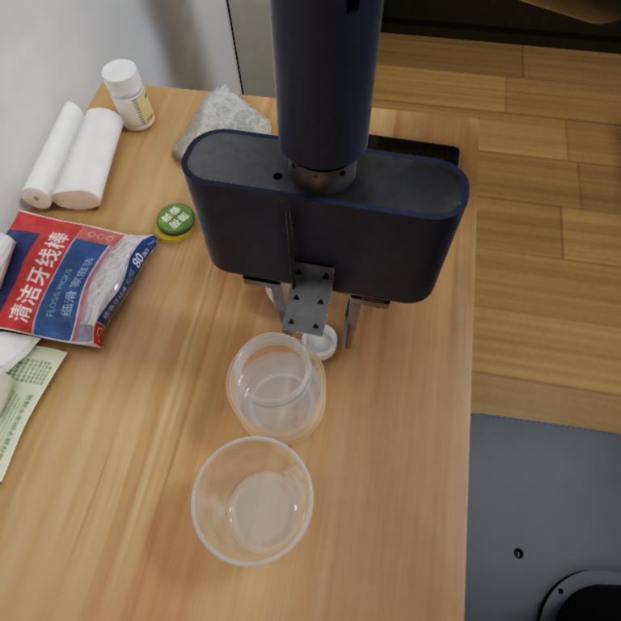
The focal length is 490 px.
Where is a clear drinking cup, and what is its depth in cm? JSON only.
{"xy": [230, 511], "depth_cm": 37.4}
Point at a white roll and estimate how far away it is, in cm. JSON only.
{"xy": [40, 172], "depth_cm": 51.0}
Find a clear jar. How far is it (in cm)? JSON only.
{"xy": [291, 399], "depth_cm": 34.2}
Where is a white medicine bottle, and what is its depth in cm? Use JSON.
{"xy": [136, 104], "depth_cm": 55.9}
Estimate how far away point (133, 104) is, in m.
0.56
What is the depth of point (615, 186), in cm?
148.5
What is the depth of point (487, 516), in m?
0.69
